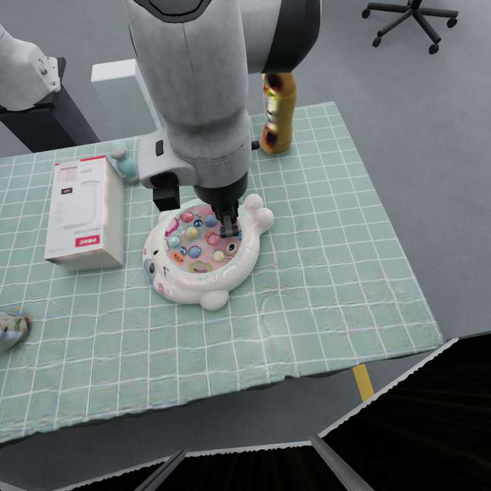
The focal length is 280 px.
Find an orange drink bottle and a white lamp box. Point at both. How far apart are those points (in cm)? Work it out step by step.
Orange drink bottle: at (276, 103), depth ≈ 50.3 cm
White lamp box: at (75, 190), depth ≈ 51.2 cm
Gap across the image ≈ 40.5 cm
Depth gap = 51.2 - 50.3 = 0.9 cm
Distance = sqrt(gap across the image^2 + depth gap^2) = sqrt(40.5^2 + 0.9^2) = 40.5 cm
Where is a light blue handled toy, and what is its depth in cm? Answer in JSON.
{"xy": [121, 151], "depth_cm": 55.6}
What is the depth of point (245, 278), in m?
0.50
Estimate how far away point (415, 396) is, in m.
0.77
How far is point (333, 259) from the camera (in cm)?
51.7
